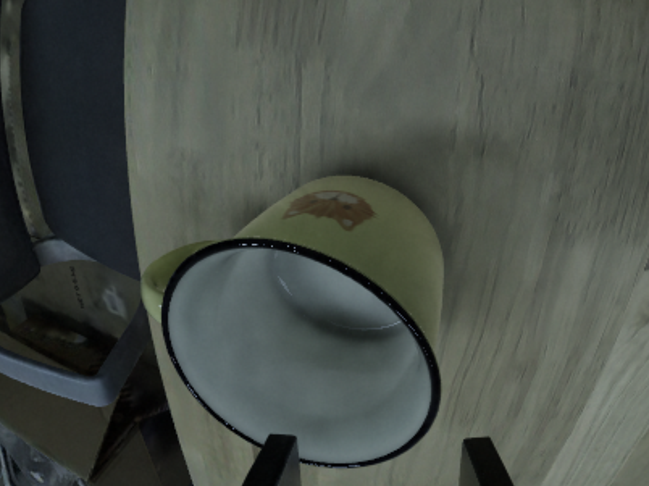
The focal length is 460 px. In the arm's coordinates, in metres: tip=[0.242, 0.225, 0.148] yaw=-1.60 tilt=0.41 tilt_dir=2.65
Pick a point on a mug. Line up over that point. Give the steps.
Mug: pixel (249, 309)
Where the gripper would land: (428, 276)
Offset right in the image: about -0.074 m
Offset up in the image: about -0.010 m
Image right, in the arm's axes = (cos(yaw), sin(yaw)) = (cos(-1.60), sin(-1.60)) = (-0.029, -1.000)
Image up, in the arm's axes = (-sin(yaw), cos(yaw)) = (1.000, -0.029)
Move = offset right * image right + offset up * image up = -0.074 * (-0.029, -1.000) + (-0.010) * (1.000, -0.029) = (-0.008, 0.074) m
New position = tip + move = (0.242, 0.225) + (-0.008, 0.074) = (0.234, 0.299) m
Length of the move = sqrt((-0.008)^2 + 0.074^2) = 0.074 m
Lined up already (within 0.02 m)? 0.074 >= 0.02, so no
